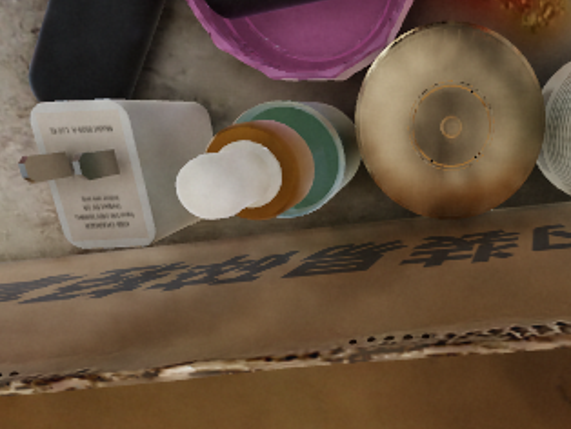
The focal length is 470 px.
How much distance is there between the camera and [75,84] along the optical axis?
0.185m

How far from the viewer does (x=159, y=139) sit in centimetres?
15.4

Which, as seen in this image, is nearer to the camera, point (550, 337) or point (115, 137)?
point (550, 337)

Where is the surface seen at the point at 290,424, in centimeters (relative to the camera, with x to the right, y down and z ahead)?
(0.4, 9.1, 20.4)

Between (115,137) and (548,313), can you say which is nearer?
(548,313)

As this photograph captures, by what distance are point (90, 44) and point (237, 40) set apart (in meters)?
0.046

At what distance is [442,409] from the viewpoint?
182 millimetres

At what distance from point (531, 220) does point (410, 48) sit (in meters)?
0.065

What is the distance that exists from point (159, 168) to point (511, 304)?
0.356ft

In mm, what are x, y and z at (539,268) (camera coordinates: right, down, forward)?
(57, 12, 93)

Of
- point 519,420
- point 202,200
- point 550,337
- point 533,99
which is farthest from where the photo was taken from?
point 519,420

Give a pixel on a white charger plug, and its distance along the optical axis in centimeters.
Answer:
(135, 140), 14.4 centimeters

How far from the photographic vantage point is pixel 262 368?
7.9cm

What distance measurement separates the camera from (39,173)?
141 millimetres

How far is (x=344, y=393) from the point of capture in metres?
0.193

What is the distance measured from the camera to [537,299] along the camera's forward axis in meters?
0.078

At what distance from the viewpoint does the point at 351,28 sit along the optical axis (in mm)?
164

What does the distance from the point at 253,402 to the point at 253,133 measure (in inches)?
5.39
